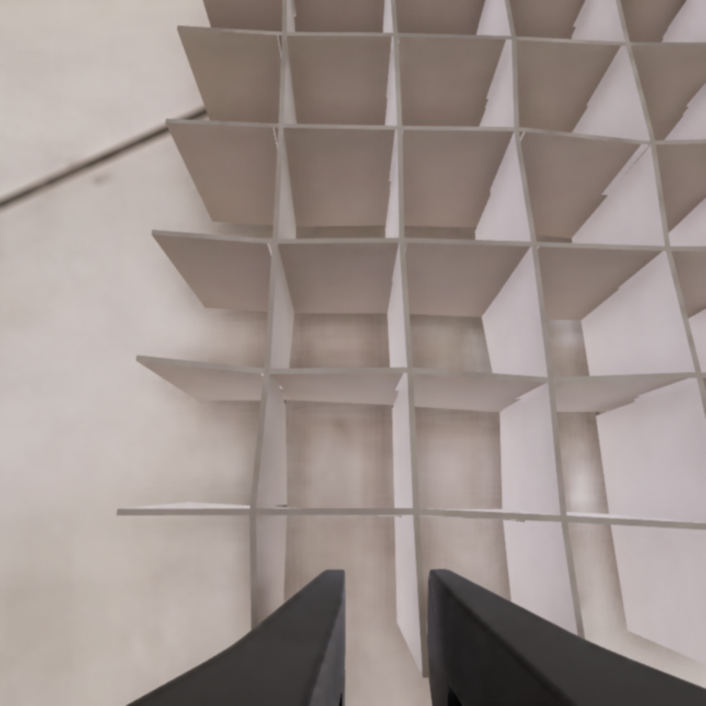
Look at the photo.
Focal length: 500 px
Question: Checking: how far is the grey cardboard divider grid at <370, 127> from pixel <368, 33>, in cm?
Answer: 1.9 cm

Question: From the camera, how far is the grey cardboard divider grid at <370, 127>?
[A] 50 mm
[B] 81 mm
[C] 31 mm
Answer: [B]

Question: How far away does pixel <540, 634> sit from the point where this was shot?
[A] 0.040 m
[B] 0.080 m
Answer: [A]

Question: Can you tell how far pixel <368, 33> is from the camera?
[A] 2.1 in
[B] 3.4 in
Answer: [B]

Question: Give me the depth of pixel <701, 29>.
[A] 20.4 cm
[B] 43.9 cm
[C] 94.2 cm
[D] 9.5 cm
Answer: [D]

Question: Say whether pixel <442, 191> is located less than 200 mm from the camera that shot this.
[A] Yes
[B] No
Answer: [A]

